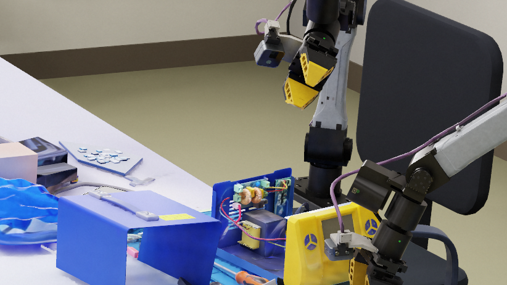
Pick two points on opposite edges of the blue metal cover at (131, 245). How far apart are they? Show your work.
True size: about 27.8 cm
Endpoints: (56, 245), (217, 245)
Size in pixels = 217 - 56 = 161 px
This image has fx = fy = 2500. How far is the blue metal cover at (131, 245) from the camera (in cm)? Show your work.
Depth = focal length * true size / size in pixels = 2500 * 27.8 / 161 = 431.7 cm
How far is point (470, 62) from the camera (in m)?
5.237
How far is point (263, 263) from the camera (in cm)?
435.3
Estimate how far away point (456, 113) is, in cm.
529.8
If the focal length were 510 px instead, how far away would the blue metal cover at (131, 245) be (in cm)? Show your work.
Depth = focal length * true size / size in pixels = 510 * 27.8 / 161 = 88.1 cm
